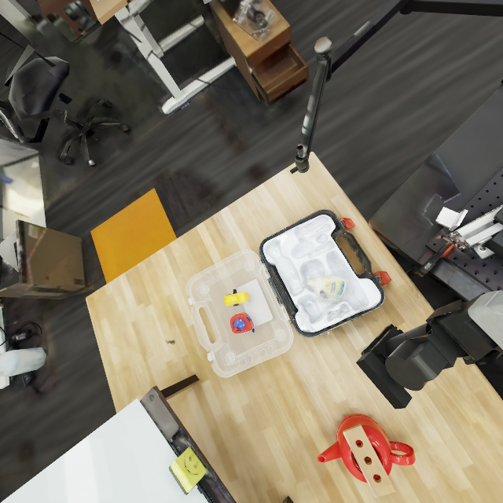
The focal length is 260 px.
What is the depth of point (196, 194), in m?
1.740
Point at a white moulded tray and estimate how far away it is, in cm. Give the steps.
Location: (294, 264)
Edge pixels: (298, 224), (343, 318)
Size in the image = sqrt((343 - 298)^2 + (318 - 224)^2) = 104 px
Physical size ≈ 26.3 cm
Distance = focal length * physical size / size in the image = 260 * 26.3 / 104 = 65.8 cm
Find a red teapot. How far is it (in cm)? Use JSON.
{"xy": [379, 433], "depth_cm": 52.4}
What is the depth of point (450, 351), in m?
0.382
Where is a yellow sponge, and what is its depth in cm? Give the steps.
Location: (189, 467)
Edge pixels: (176, 459), (198, 482)
Size in the image = sqrt((198 - 176)^2 + (482 - 459)^2) = 32 px
Physical size ≈ 5.3 cm
Distance = focal length * physical size / size in the image = 260 * 5.3 / 32 = 43.1 cm
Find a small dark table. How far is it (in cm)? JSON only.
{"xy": [157, 407], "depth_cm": 53.2}
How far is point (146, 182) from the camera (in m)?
1.886
